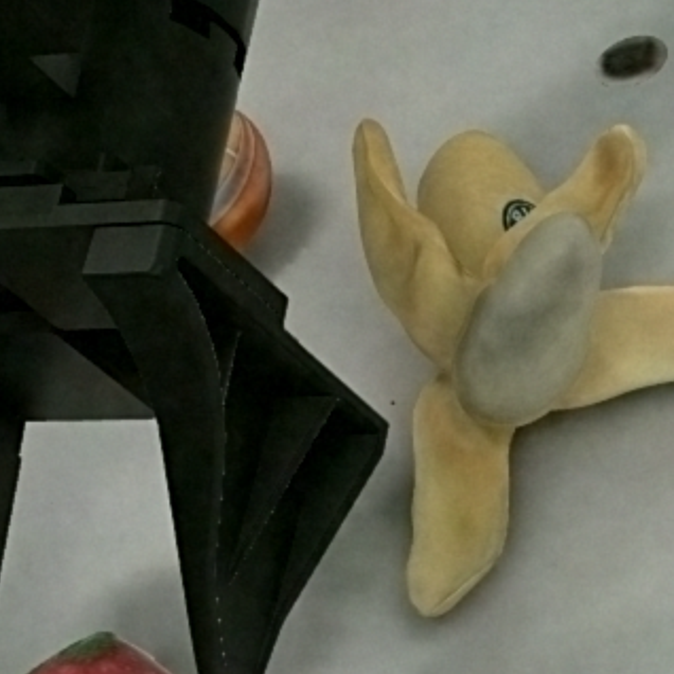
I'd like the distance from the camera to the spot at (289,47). 97.8 cm
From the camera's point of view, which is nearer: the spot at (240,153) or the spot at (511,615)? The spot at (511,615)
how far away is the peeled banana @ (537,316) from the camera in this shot 74.0 cm
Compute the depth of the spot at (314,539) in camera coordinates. 72.1 cm
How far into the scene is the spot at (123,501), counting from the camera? 83.7 cm
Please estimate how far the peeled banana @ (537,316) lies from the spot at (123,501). 15.0 cm
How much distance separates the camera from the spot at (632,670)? 71.9 cm
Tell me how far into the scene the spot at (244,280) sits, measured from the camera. 67.5 cm
